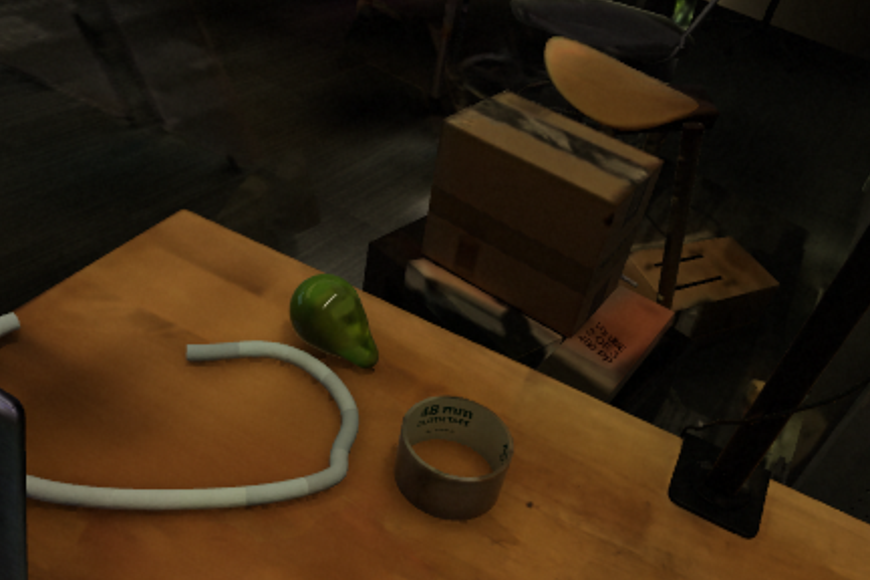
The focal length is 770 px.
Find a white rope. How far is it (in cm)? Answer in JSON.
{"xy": [81, 498], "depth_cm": 52.1}
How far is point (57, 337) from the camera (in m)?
0.64
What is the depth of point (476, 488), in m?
0.56
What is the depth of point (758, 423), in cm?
59.1
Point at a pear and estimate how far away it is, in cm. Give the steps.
Position in the image: (335, 313)
Edges: (314, 275), (341, 358)
Apparent size = √((341 − 314)² + (358 − 275)²) = 87 px
Physical size ≈ 7.4 cm
Depth = focal length × physical size / apparent size = 770 × 7.4 / 87 = 65.5 cm
